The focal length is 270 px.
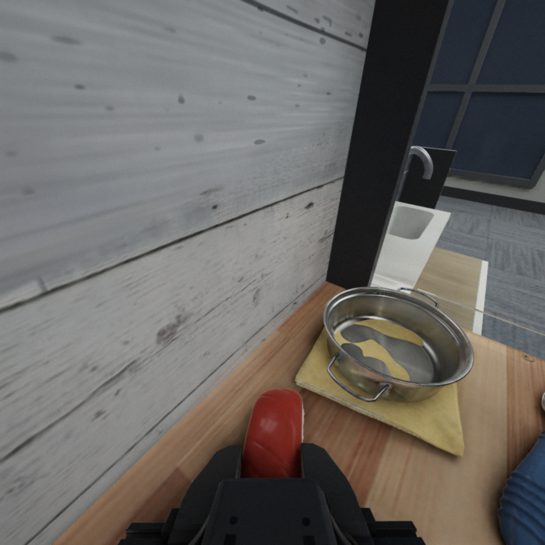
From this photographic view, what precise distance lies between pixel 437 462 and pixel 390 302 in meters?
0.116

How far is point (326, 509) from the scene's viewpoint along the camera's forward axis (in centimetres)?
6.3

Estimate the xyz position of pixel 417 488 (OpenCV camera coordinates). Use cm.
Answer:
(7.8, 11.7, 14.3)

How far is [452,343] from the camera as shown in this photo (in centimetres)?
19.3

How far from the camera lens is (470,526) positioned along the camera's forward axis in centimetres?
13.1

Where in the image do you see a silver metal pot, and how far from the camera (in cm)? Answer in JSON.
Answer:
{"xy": [432, 373], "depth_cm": 19.4}

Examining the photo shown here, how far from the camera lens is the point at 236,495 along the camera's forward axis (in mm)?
65

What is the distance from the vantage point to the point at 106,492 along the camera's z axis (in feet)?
0.448

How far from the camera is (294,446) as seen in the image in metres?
0.129

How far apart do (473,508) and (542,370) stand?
143mm

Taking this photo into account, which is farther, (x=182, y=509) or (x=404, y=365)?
(x=404, y=365)

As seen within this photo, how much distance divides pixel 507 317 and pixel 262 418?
1501 millimetres

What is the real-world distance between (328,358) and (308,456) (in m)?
0.091

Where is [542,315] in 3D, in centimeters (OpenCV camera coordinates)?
(123.1, 19.8, 121.3)

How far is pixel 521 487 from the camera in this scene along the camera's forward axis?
0.134 meters

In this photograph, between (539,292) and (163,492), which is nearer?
(163,492)

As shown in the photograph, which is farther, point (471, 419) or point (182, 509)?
point (471, 419)

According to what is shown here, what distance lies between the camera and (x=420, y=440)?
164 mm
